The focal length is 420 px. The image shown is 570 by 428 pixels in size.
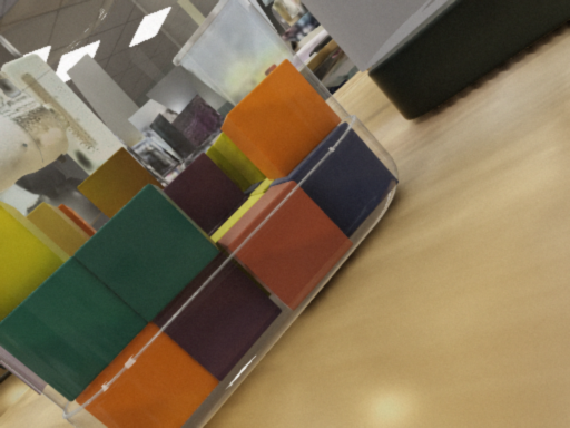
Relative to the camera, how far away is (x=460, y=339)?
0.066 metres

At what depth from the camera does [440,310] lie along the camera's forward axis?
0.075 meters

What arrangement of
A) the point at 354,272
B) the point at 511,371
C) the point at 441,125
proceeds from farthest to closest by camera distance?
the point at 441,125 → the point at 354,272 → the point at 511,371

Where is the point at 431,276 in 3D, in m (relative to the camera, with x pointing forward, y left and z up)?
(0.085, -0.030, -0.013)

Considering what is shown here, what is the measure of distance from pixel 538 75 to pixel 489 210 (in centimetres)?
6.3

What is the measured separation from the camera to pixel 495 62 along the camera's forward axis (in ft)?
0.488

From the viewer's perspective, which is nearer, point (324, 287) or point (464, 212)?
point (464, 212)

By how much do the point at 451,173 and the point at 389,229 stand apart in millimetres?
23

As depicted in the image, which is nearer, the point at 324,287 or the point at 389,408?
the point at 389,408

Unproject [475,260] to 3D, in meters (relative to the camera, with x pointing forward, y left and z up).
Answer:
(0.078, -0.036, -0.009)

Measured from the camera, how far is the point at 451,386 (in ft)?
0.197

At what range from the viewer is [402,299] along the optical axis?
0.283 feet

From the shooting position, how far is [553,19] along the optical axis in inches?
5.26

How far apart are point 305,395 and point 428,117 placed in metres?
0.132

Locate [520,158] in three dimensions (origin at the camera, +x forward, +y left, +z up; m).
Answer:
(0.094, -0.053, 0.012)

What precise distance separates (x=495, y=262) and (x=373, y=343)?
2.7 cm

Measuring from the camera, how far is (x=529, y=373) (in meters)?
0.052

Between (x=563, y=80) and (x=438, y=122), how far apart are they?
55mm

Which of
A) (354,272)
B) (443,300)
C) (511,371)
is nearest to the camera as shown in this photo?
(511,371)

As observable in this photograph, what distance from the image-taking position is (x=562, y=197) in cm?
7.3

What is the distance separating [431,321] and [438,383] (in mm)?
14

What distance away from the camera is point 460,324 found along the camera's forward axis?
0.068m

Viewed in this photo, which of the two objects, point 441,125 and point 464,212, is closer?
point 464,212
